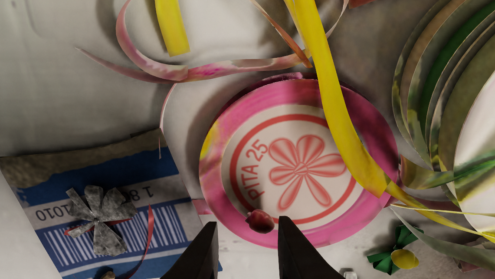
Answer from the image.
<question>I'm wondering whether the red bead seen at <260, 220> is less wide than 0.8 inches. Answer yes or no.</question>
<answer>yes</answer>
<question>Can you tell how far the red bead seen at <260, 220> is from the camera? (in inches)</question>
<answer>4.4 inches</answer>
